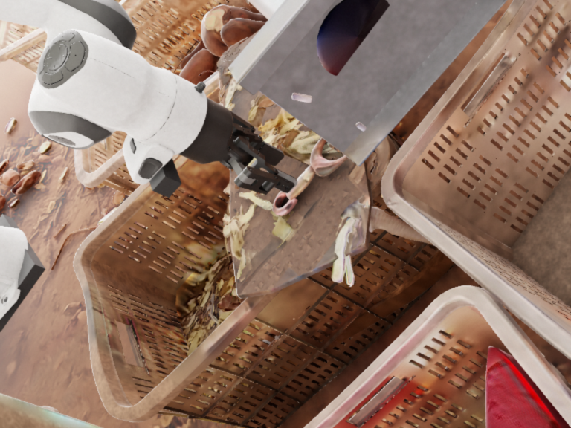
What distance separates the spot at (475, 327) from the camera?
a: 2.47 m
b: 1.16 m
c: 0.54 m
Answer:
b
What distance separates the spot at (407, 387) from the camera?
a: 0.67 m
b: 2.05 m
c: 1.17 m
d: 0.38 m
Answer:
c
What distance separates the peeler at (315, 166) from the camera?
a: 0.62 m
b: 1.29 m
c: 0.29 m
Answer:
b
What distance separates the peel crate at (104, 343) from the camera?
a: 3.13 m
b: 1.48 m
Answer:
b
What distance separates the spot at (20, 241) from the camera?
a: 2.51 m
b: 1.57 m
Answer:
b
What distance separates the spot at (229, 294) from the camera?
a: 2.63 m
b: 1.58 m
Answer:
b
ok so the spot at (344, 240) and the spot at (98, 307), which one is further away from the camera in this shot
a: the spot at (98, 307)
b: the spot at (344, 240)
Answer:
a
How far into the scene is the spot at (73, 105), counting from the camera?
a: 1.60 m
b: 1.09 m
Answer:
b
